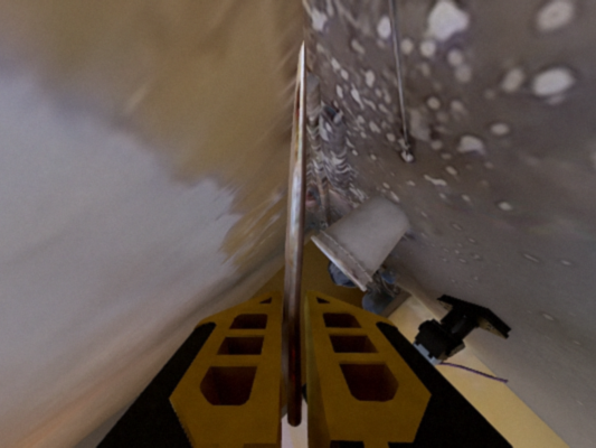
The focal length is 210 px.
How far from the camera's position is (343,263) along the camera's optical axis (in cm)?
44.4

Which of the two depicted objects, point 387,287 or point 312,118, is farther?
point 387,287

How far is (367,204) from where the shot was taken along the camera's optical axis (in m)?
0.51

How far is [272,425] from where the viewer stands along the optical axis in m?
0.03

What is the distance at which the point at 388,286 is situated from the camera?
51.81 inches

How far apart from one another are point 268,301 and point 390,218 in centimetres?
45.4

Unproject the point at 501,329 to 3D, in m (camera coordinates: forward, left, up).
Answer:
(0.512, -0.477, -0.248)

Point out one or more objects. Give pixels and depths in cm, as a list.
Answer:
- plastic bucket (357, 236): 46.8 cm
- long thin grey stick (393, 31): 20.9 cm
- long brownish pole (312, 89): 35.3 cm

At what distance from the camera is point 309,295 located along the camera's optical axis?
85mm

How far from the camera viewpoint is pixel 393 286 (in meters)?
1.30

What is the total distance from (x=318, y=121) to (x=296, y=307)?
43.5 cm

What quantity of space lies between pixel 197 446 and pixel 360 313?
5.5 centimetres

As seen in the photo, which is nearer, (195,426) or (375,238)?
(195,426)

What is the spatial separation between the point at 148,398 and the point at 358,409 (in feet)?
0.12

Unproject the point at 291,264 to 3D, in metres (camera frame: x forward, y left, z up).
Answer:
(0.065, 0.002, -0.013)

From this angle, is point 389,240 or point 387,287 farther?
point 387,287

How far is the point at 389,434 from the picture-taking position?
33 millimetres

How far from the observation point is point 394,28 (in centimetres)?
20.7
